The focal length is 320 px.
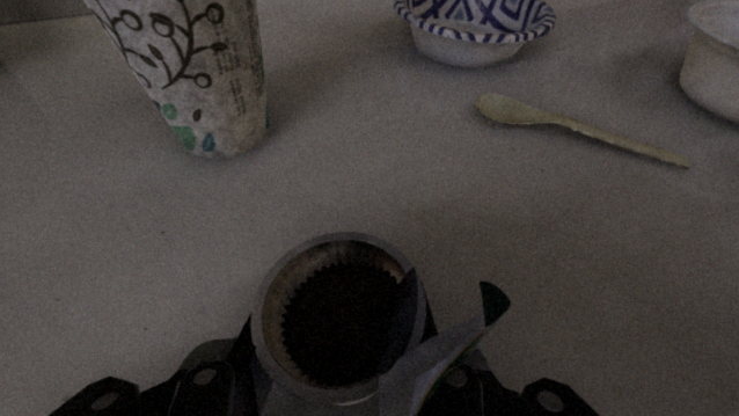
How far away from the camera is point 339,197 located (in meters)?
0.191

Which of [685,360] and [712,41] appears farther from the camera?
[712,41]

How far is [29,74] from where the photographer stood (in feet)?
0.909

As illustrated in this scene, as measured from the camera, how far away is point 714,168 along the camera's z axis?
216mm

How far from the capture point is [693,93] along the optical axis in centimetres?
26.6

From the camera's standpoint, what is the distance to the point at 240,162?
20.9 cm

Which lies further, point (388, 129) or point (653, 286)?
point (388, 129)

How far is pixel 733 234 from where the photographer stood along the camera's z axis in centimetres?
17.9

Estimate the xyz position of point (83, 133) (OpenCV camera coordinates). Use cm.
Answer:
(-19.9, -5.2, 22.5)

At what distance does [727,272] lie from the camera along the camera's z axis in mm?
163

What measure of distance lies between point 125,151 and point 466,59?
0.916ft

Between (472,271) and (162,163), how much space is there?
0.648ft

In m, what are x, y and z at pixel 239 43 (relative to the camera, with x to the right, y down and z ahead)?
(-0.067, -0.085, 0.167)

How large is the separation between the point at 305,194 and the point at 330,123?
73 mm

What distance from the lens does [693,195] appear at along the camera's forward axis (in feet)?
0.652

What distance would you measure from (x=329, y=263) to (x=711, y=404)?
15.5 cm

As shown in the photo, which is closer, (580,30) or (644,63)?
(644,63)
